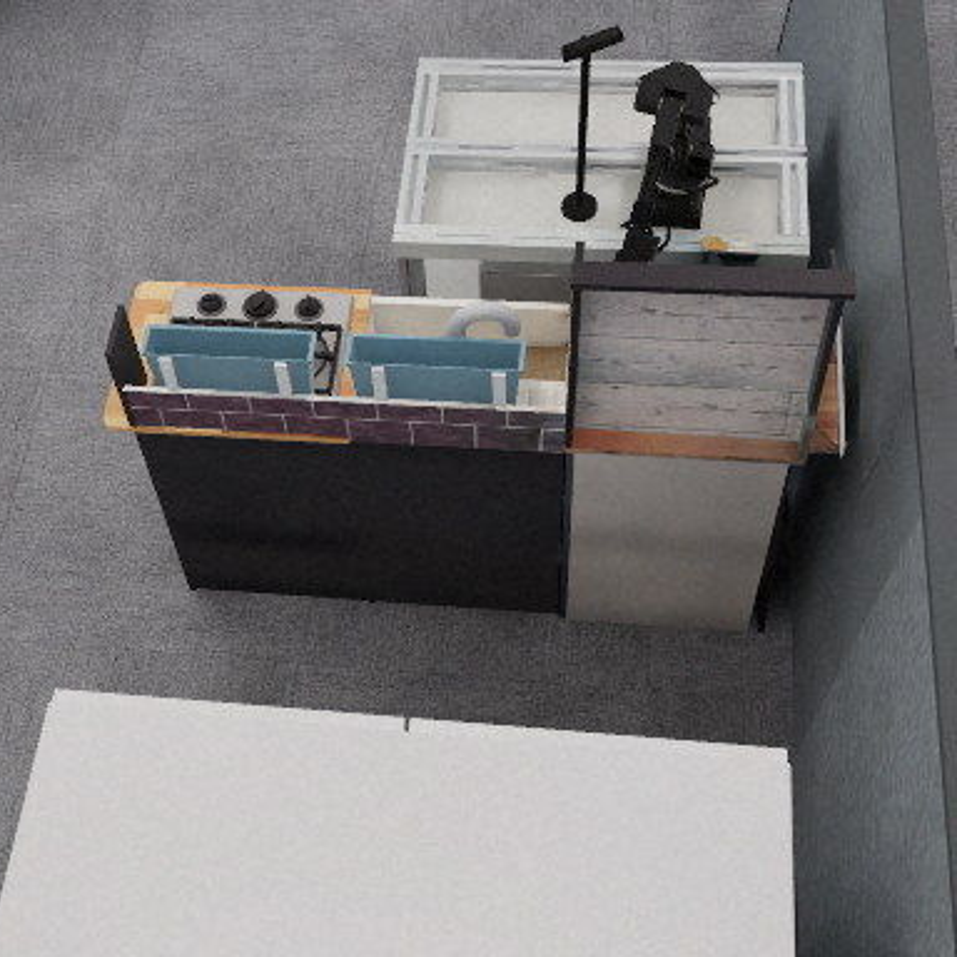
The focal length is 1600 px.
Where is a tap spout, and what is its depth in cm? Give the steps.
Pixel: (489, 310)
Edge pixels: (451, 318), (520, 320)
Size in pixels = sqrt((520 - 451)^2 + (320 - 318)^2) = 69 px
Physical size: about 9.7 cm
Depth = focal length * physical size / size in pixels = 1600 * 9.7 / 69 = 224.9 cm
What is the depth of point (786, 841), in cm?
180.5
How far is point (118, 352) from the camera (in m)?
2.340
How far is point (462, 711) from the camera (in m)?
2.716
